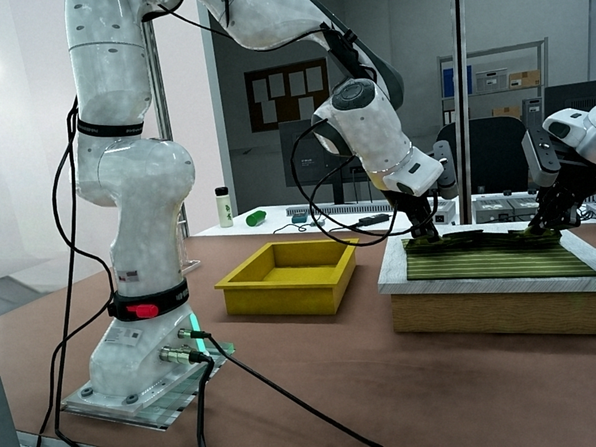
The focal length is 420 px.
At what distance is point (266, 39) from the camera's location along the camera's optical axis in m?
0.673

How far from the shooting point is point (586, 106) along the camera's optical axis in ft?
5.737

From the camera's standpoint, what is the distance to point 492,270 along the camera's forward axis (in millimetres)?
733

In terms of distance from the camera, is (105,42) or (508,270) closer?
(105,42)

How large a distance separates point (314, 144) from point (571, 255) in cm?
155.9

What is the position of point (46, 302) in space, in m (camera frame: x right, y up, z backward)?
(-0.731, -0.229, -1.211)

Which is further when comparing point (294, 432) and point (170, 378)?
point (170, 378)

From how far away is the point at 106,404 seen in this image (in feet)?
2.034

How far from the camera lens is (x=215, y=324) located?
91.8 cm

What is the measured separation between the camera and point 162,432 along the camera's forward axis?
58.2 cm

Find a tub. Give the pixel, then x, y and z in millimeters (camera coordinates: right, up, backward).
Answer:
(266,284), at (-68, -133, -909)

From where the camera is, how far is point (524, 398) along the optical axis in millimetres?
561

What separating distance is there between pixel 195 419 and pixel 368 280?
0.590m

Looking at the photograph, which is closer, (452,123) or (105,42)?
(105,42)

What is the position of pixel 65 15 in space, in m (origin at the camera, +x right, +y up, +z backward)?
(-0.344, 0.308, -0.616)

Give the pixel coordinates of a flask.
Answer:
(225, 219)

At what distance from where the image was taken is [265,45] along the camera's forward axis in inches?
27.01

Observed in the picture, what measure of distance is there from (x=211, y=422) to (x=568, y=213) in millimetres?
649

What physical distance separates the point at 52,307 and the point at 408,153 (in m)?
1.050
